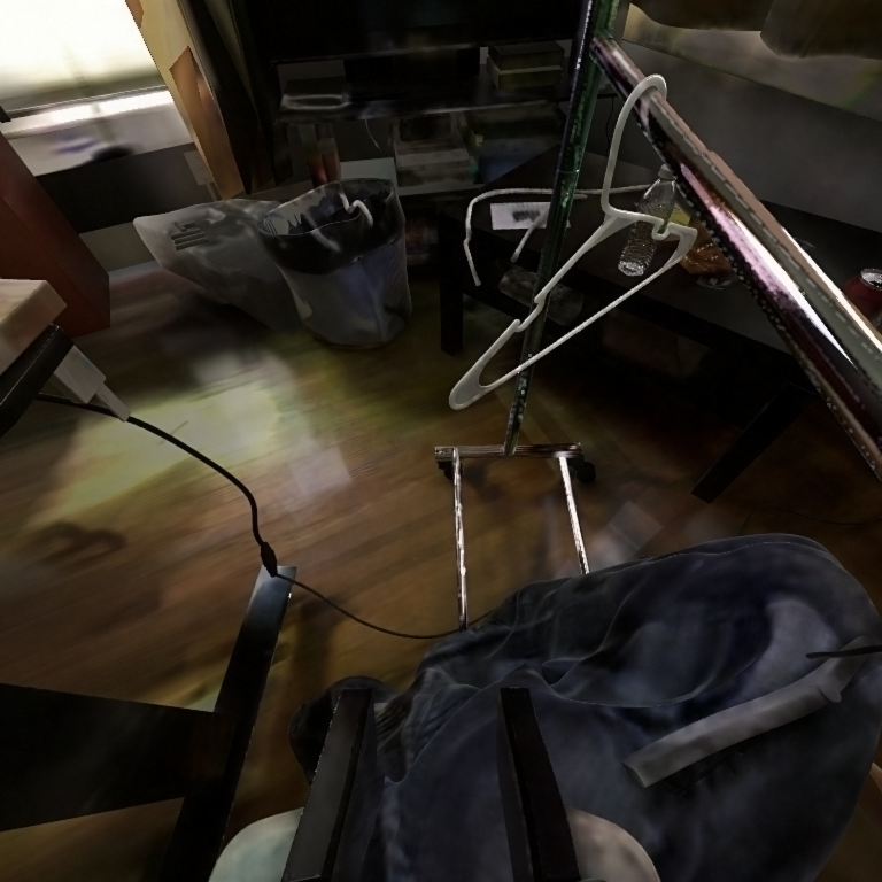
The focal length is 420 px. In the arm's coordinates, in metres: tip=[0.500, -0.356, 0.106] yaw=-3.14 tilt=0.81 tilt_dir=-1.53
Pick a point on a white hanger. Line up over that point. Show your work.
White hanger: pixel (462, 397)
Spot straight below the gripper: (449, 733)
Offset right in the picture ≈ 0.013 m
Offset up in the picture ≈ 0.286 m
Picture right, in the arm's axes = (cos(yaw), sin(yaw)) = (cos(-3.14), sin(-3.14)) = (-1.000, -0.002)
Picture up, in the arm's axes = (-sin(yaw), cos(yaw)) = (0.002, -1.000)
Move = offset right × picture right + offset up × picture up = 0.013 × (-1.000, -0.002) + 0.286 × (0.002, -1.000) = (-0.012, -0.286) m
New position = tip + move = (0.500, -0.356) + (-0.012, -0.286) = (0.488, -0.642) m
Length of the move = √((-0.012)² + (-0.286)²) = 0.286 m
Lined up to begin with (within 0.02 m)? 0.286 ≥ 0.02, so no
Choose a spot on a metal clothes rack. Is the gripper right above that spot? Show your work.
Metal clothes rack: pixel (784, 299)
Spot straight below the gripper: (449, 733)
Offset right in the picture ≈ 0.144 m
Offset up in the picture ≈ 0.147 m
Picture right, in the arm's axes = (cos(yaw), sin(yaw)) = (cos(-3.14), sin(-3.14)) = (-1.000, -0.002)
Picture up, in the arm's axes = (-sin(yaw), cos(yaw)) = (0.002, -1.000)
Move = offset right × picture right + offset up × picture up = 0.144 × (-1.000, -0.002) + 0.147 × (0.002, -1.000) = (-0.144, -0.147) m
New position = tip + move = (0.500, -0.356) + (-0.144, -0.147) = (0.356, -0.503) m
Length of the move = √((-0.144)² + (-0.147)²) = 0.206 m
Lined up (within 0.02 m)? 0.206 ≥ 0.02, so no
